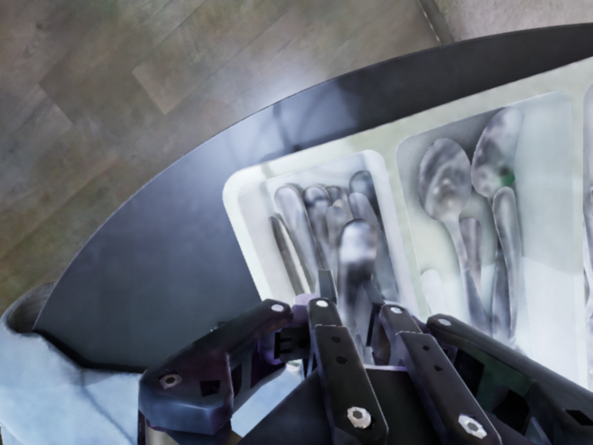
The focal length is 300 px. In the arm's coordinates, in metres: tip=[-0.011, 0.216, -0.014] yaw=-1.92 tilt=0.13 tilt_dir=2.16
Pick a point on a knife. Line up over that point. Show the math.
Knife: at (294, 272)
Where the gripper would land: (335, 249)
Offset right in the image ≈ -0.028 m
Offset up in the image ≈ -0.025 m
Image right, in the arm's axes = (cos(yaw), sin(yaw)) = (cos(-1.92), sin(-1.92)) = (-0.342, -0.940)
Image up, in the arm's axes = (-sin(yaw), cos(yaw)) = (0.940, -0.342)
Move = offset right × image right + offset up × image up = -0.028 × (-0.342, -0.940) + (-0.025) × (0.940, -0.342) = (-0.014, 0.035) m
Target = tip + move = (-0.011, 0.216) + (-0.014, 0.035) = (-0.025, 0.251) m
Distance to move = √((-0.014)² + 0.035²) = 0.038 m
Lined up to begin with (within 0.02 m)? 0.038 ≥ 0.02, so no
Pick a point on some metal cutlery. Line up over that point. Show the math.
Metal cutlery: at (365, 186)
Where the gripper would land: (335, 249)
Offset right in the image ≈ 0.013 m
Offset up in the image ≈ 0.045 m
Image right, in the arm's axes = (cos(yaw), sin(yaw)) = (cos(-1.92), sin(-1.92)) = (-0.342, -0.940)
Image up, in the arm's axes = (-sin(yaw), cos(yaw)) = (0.940, -0.342)
Move = offset right × image right + offset up × image up = 0.013 × (-0.342, -0.940) + 0.045 × (0.940, -0.342) = (0.038, -0.028) m
Target = tip + move = (-0.011, 0.216) + (0.038, -0.028) = (0.027, 0.188) m
Distance to move = √(0.038² + (-0.028)²) = 0.047 m
Lined up to begin with (within 0.02 m)? 0.047 ≥ 0.02, so no
